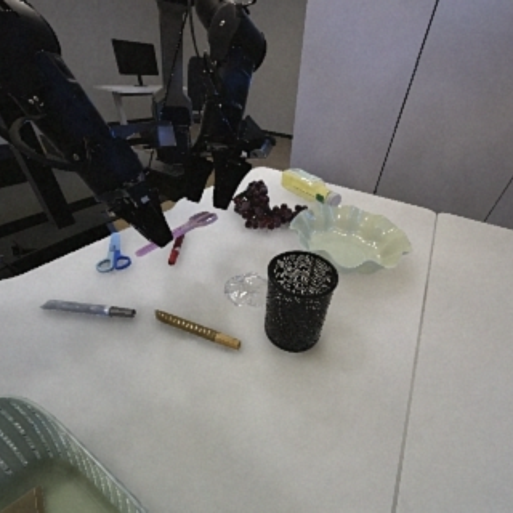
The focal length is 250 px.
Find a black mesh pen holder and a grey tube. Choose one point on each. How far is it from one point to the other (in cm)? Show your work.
Black mesh pen holder: pixel (292, 326), depth ≈ 29.2 cm
Grey tube: pixel (95, 310), depth ≈ 34.4 cm
Gap across the image ≈ 26.7 cm
Depth gap = 34.4 - 29.2 = 5.2 cm
Total distance = √(gap across the image² + depth gap²) = √(26.7² + 5.2²) = 27.2 cm
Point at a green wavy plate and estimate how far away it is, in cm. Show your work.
Pixel: (369, 254)
Opposite edges: (298, 236), (410, 243)
Apparent span = √((410 - 298)² + (243 - 236)²) = 112 px
True span ≈ 20.6 cm
Distance from the camera = focal length × true span / apparent span = 250 × 20.6 / 112 = 46.0 cm
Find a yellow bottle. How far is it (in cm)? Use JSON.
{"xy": [292, 180], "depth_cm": 71.9}
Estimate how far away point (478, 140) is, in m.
0.845
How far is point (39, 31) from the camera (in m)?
0.216
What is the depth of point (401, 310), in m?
0.395
